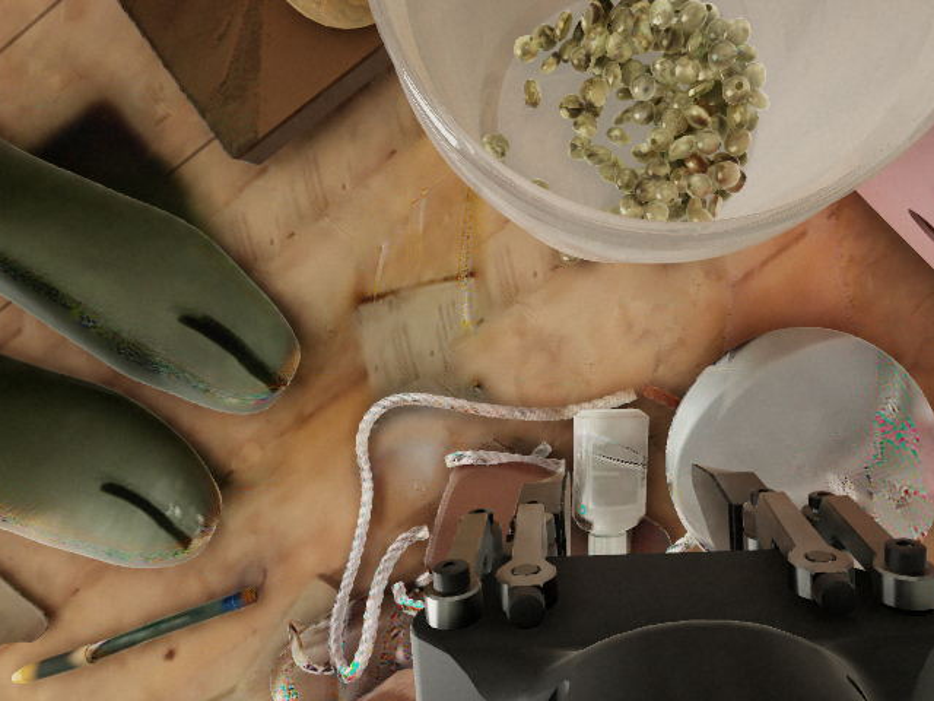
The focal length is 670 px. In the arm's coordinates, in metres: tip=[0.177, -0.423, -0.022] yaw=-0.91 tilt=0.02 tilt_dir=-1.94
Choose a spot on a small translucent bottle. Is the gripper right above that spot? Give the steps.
Small translucent bottle: at (612, 443)
Where the gripper would land: (617, 427)
Offset right in the picture ≈ -0.003 m
Offset up in the picture ≈ -0.007 m
Picture right, in the arm's axes = (cos(yaw), sin(yaw)) = (cos(-0.91), sin(-0.91)) = (0.614, -0.790)
Picture up, in the arm's axes = (-sin(yaw), cos(yaw)) = (0.790, 0.614)
Move = offset right × picture right + offset up × picture up = -0.003 × (0.614, -0.790) + (-0.007) × (0.790, 0.614) = (-0.007, -0.002) m
Target = tip + move = (0.177, -0.423) + (-0.007, -0.002) = (0.170, -0.425) m
Distance to move = √((-0.007)² + (-0.002)²) = 0.007 m
Lined up (within 0.02 m)? 0.007 < 0.02, so yes
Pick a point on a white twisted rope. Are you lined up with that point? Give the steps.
White twisted rope: at (393, 552)
Where the gripper would land: (617, 427)
Offset right in the picture ≈ -0.102 m
Offset up in the picture ≈ -0.047 m
Picture right, in the arm's axes = (cos(yaw), sin(yaw)) = (cos(-0.91), sin(-0.91)) = (0.614, -0.790)
Picture up, in the arm's axes = (-sin(yaw), cos(yaw)) = (0.790, 0.614)
Move = offset right × picture right + offset up × picture up = -0.102 × (0.614, -0.790) + (-0.047) × (0.790, 0.614) = (-0.100, 0.052) m
Target = tip + move = (0.177, -0.423) + (-0.100, 0.052) = (0.077, -0.371) m
Distance to move = √((-0.100)² + 0.052²) = 0.113 m
Lined up (within 0.02 m)? 0.113 ≥ 0.02, so no
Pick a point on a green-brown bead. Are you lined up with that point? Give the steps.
Green-brown bead: at (683, 123)
Where the gripper would land: (617, 427)
Offset right in the picture ≈ 0.034 m
Offset up in the picture ≈ 0.129 m
Picture right, in the arm's axes = (cos(yaw), sin(yaw)) = (cos(-0.91), sin(-0.91)) = (0.614, -0.790)
Picture up, in the arm's axes = (-sin(yaw), cos(yaw)) = (0.790, 0.614)
Move = offset right × picture right + offset up × picture up = 0.034 × (0.614, -0.790) + 0.129 × (0.790, 0.614) = (0.123, 0.052) m
Target = tip + move = (0.177, -0.423) + (0.123, 0.052) = (0.300, -0.371) m
Distance to move = √(0.123² + 0.052²) = 0.134 m
Lined up (within 0.02 m)? 0.134 ≥ 0.02, so no
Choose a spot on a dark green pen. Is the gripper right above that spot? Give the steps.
Dark green pen: at (241, 596)
Where the gripper would land: (617, 427)
Offset right in the picture ≈ -0.189 m
Offset up in the picture ≈ -0.076 m
Picture right, in the arm's axes = (cos(yaw), sin(yaw)) = (cos(-0.91), sin(-0.91)) = (0.614, -0.790)
Picture up, in the arm's axes = (-sin(yaw), cos(yaw)) = (0.790, 0.614)
Move = offset right × picture right + offset up × picture up = -0.189 × (0.614, -0.790) + (-0.076) × (0.790, 0.614) = (-0.176, 0.103) m
Target = tip + move = (0.177, -0.423) + (-0.176, 0.103) = (0.001, -0.320) m
Distance to move = √((-0.176)² + 0.103²) = 0.204 m
Lined up (within 0.02 m)? 0.204 ≥ 0.02, so no
